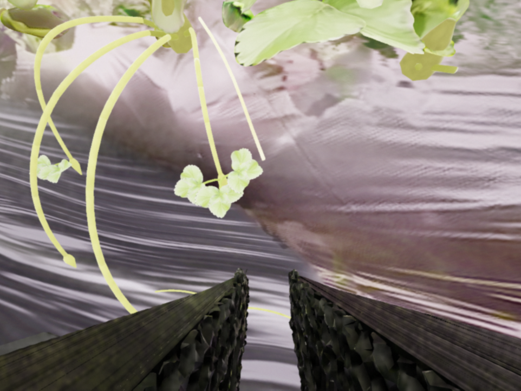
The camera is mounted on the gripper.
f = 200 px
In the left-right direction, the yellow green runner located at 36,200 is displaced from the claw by 177 millimeters to the left.
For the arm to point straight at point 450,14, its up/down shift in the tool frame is 154 millimeters up.
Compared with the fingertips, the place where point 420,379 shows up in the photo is lower.
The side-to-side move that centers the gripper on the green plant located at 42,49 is 175 millimeters to the left.
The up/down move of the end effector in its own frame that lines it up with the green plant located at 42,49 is 145 millimeters up.
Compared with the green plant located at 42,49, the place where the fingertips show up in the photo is lower.
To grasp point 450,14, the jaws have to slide right.
